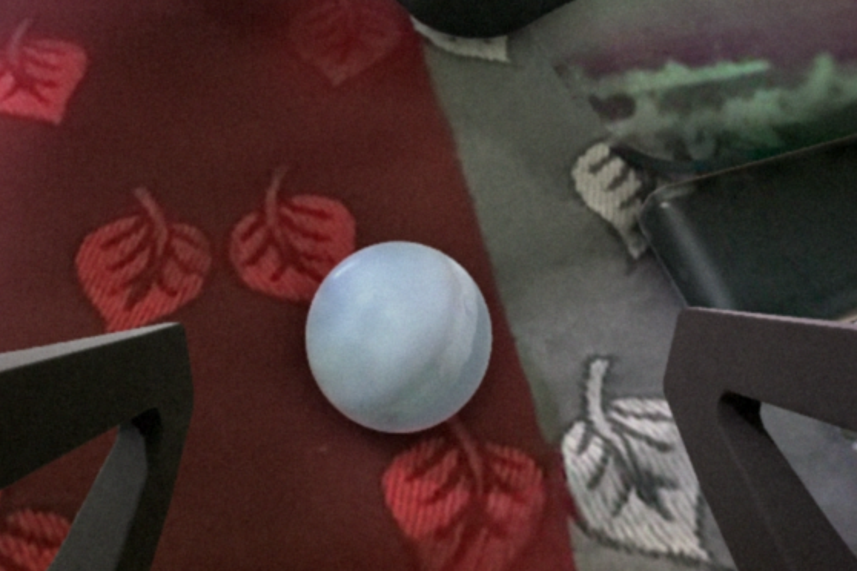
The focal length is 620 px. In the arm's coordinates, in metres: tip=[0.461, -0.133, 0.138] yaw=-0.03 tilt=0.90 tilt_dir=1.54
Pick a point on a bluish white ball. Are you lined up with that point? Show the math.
Bluish white ball: pixel (397, 344)
Spot straight below the gripper: (401, 489)
Offset right in the image: about -0.002 m
Offset up in the image: about 0.031 m
Image right, in the arm's axes = (cos(yaw), sin(yaw)) = (cos(-0.03), sin(-0.03)) = (1.000, -0.030)
Image up, in the arm's axes = (-sin(yaw), cos(yaw)) = (0.030, 1.000)
Move = offset right * image right + offset up * image up = -0.002 * (1.000, -0.030) + 0.031 * (0.030, 1.000) = (-0.001, 0.031) m
New position = tip + move = (0.461, -0.133) + (-0.001, 0.031) = (0.460, -0.102) m
Distance to move = sqrt((-0.001)^2 + 0.031^2) = 0.031 m
Lined up (within 0.02 m)? 0.031 >= 0.02, so no
